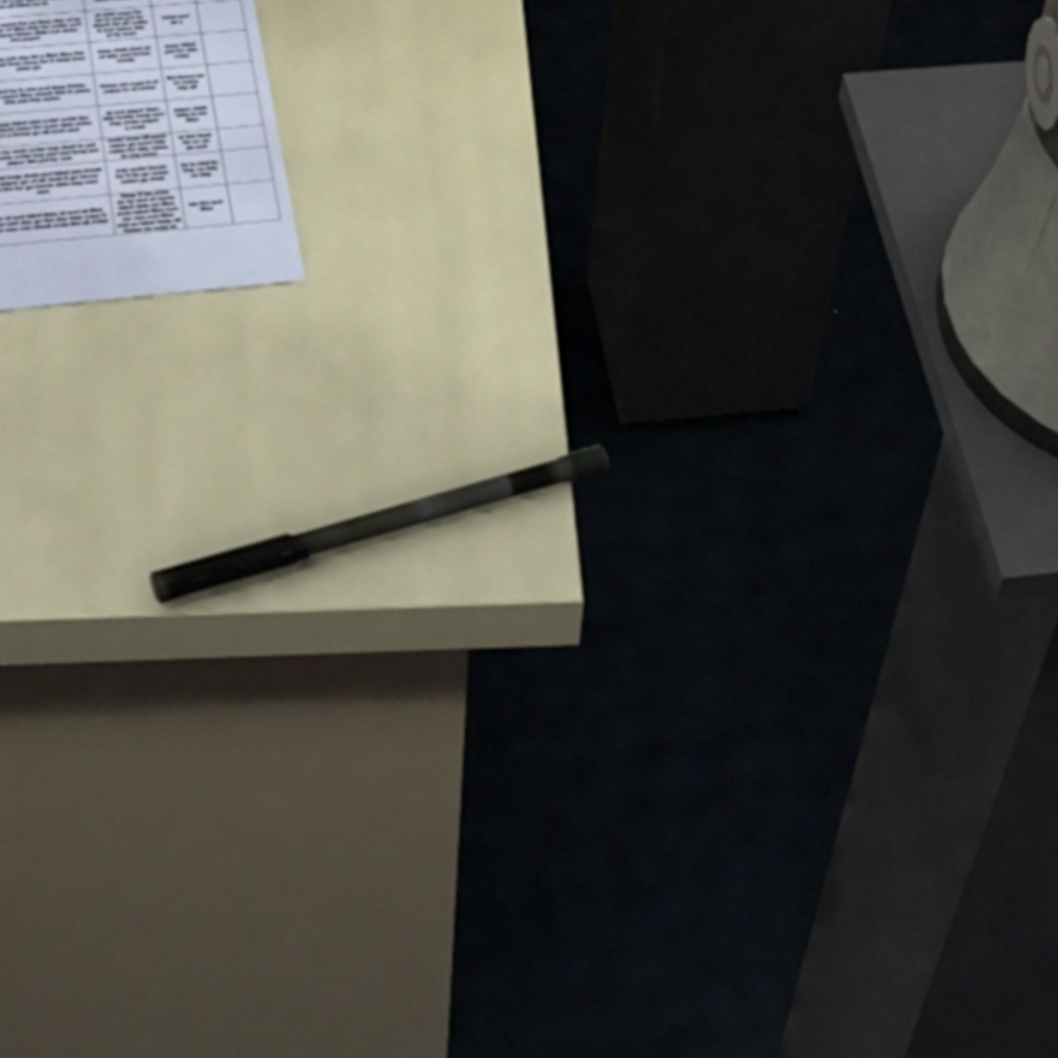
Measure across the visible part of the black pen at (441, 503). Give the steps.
Physical size ≈ 15.0 cm
Endpoints: (151, 589), (606, 456)
Size in pixels = √((606 − 151)² + (589 − 456)²) = 474 px
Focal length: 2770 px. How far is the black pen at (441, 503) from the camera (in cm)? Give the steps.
Depth = focal length × physical size / size in pixels = 2770 × 15.0 / 474 = 87.7 cm
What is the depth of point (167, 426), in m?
0.887
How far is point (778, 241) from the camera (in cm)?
173.2
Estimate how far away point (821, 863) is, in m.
1.680
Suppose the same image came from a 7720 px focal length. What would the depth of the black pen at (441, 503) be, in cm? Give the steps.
Depth = focal length × physical size / size in pixels = 7720 × 15.0 / 474 = 244.3 cm
